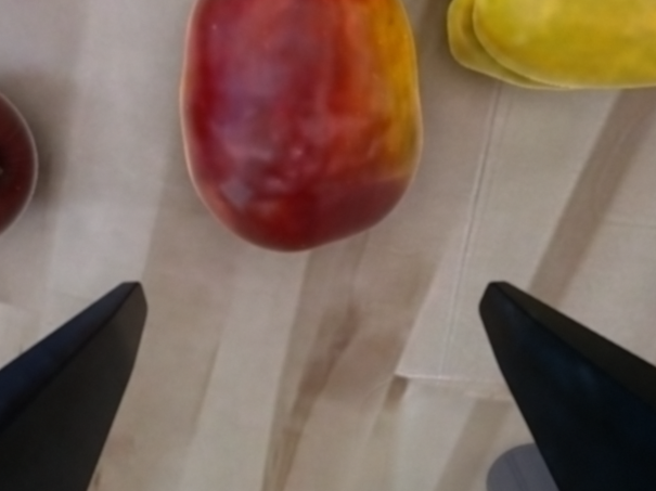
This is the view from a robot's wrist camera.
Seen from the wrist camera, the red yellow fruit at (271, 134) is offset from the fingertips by 10 mm left.
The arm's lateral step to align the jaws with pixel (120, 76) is 76 mm left.
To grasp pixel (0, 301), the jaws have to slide left.
